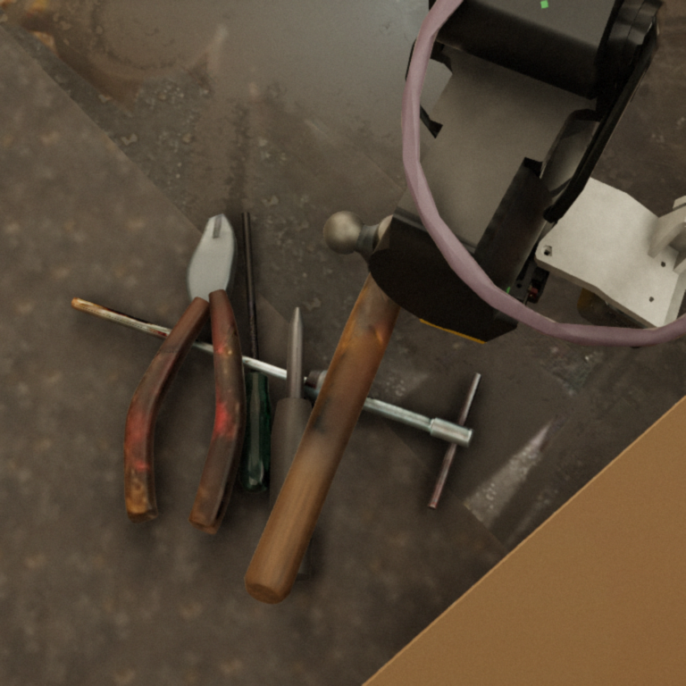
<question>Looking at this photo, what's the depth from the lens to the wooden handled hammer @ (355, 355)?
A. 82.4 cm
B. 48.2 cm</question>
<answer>A</answer>
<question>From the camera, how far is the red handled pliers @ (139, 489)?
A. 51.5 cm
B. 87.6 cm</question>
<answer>B</answer>
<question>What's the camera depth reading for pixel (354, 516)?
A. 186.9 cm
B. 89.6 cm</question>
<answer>B</answer>
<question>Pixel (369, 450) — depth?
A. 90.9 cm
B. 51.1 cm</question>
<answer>A</answer>
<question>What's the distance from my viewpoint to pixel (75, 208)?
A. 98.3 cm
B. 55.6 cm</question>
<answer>A</answer>
